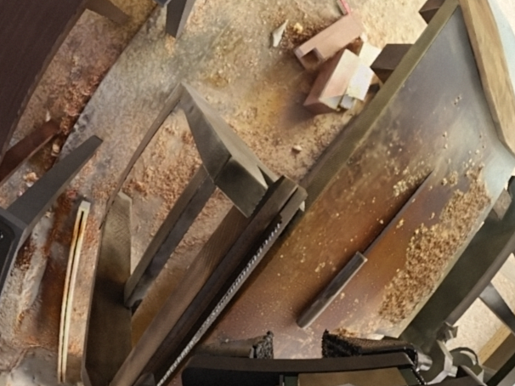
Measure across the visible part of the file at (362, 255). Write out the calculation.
True size ~ 22.0 cm
Endpoints: (298, 327), (417, 196)
Size in the image = sqrt((417 - 298)**2 + (327 - 196)**2) = 177 px
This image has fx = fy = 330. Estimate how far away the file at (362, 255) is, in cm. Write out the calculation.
Distance = focal length * true size / size in the image = 330 * 22.0 / 177 = 41.0 cm
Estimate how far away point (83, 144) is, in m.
0.779
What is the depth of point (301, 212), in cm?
31.3
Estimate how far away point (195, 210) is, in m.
0.587
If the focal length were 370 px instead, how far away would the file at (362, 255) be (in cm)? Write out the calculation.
Distance = focal length * true size / size in the image = 370 * 22.0 / 177 = 46.0 cm
